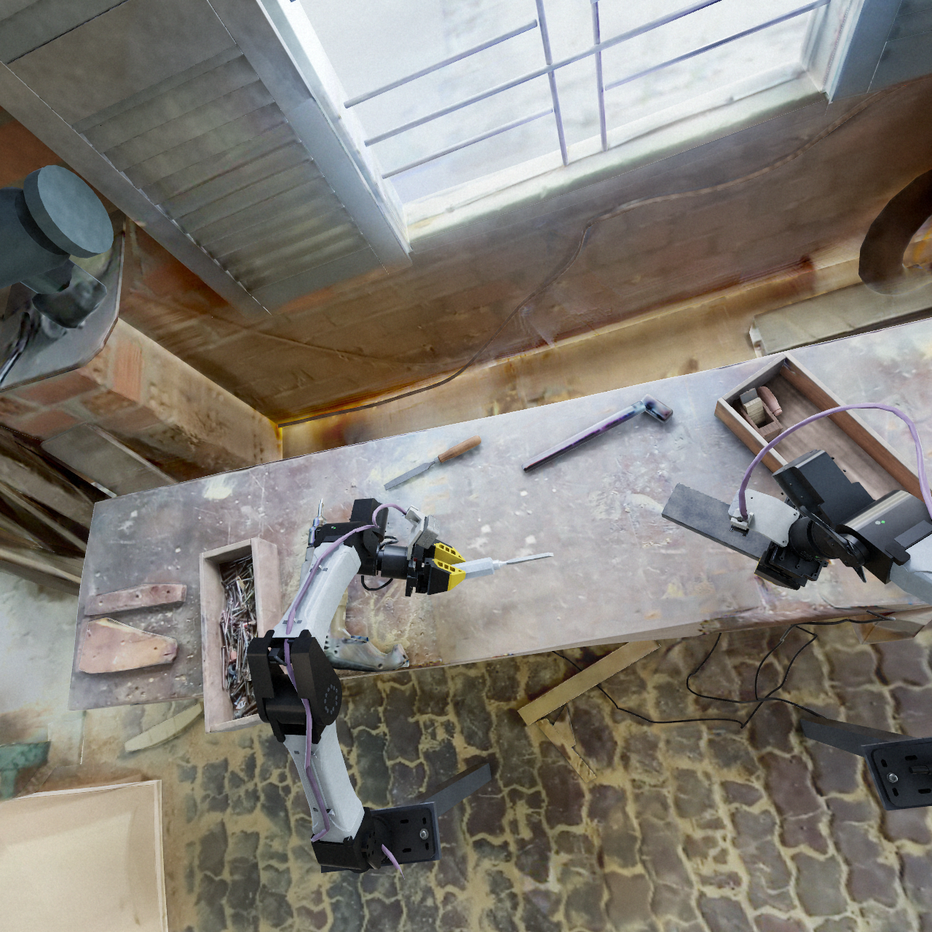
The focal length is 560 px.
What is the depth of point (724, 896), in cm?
136.5
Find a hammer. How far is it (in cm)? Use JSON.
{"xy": [629, 413], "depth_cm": 104.7}
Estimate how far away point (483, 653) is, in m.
0.999
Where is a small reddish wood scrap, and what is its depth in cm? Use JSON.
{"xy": [109, 603], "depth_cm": 124.1}
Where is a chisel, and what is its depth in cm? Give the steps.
Pixel: (488, 565)
Opposite edges: (465, 571), (553, 553)
Size in the image = sqrt((553 - 465)^2 + (571 - 553)^2) = 90 px
True size ≈ 15.5 cm
Distance = focal length * true size / size in the image = 560 * 15.5 / 90 = 96.4 cm
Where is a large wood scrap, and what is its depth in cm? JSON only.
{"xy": [108, 653], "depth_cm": 119.2}
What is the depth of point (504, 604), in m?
1.019
